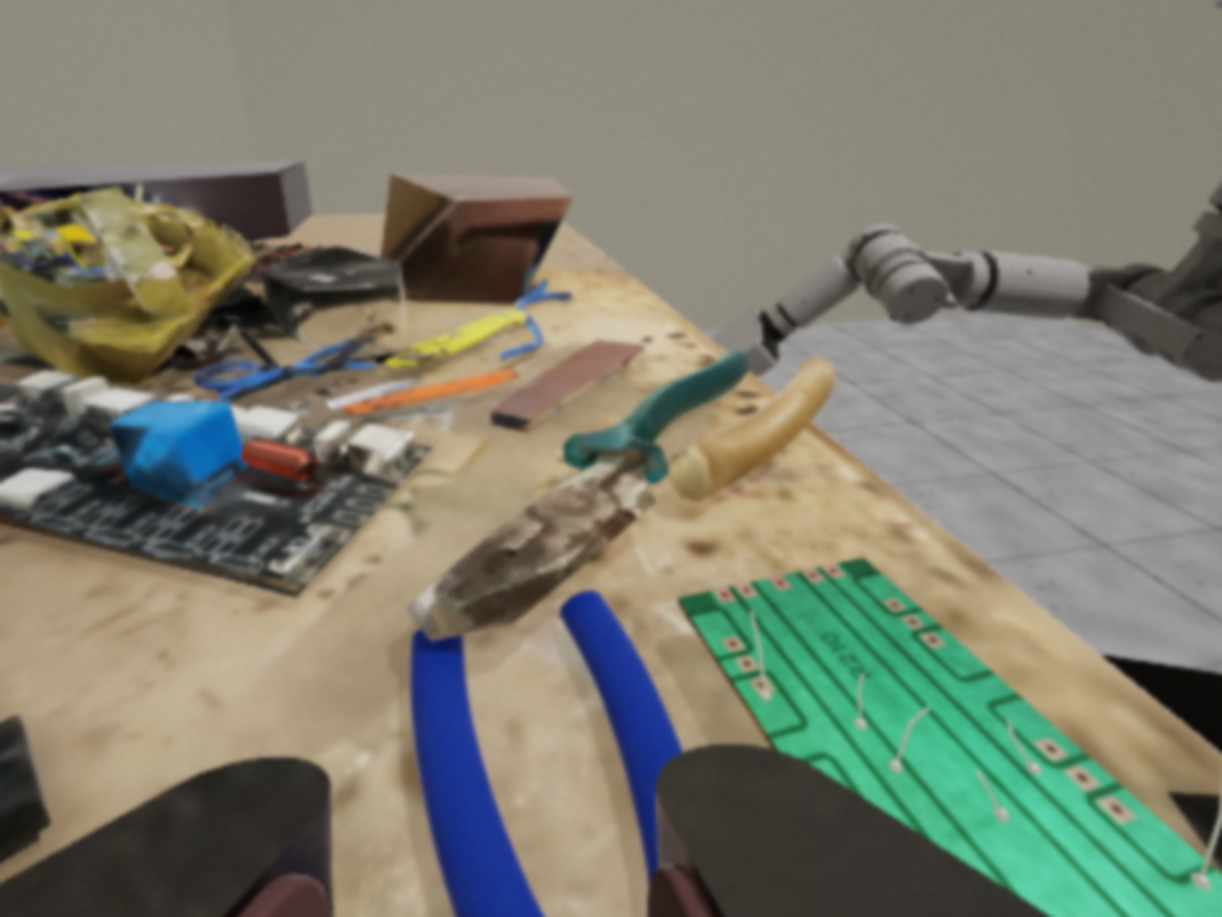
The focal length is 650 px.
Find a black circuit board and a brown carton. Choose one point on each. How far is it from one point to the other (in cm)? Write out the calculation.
Black circuit board: pixel (105, 468), depth ≈ 21.3 cm
Brown carton: pixel (447, 257), depth ≈ 37.2 cm
Gap across the image ≈ 13.2 cm
Depth gap = 37.2 - 21.3 = 15.9 cm
Total distance = √(gap across the image² + depth gap²) = √(13.2² + 15.9²) = 20.7 cm
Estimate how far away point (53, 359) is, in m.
0.301
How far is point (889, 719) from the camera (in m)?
0.118
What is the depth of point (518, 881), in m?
0.096
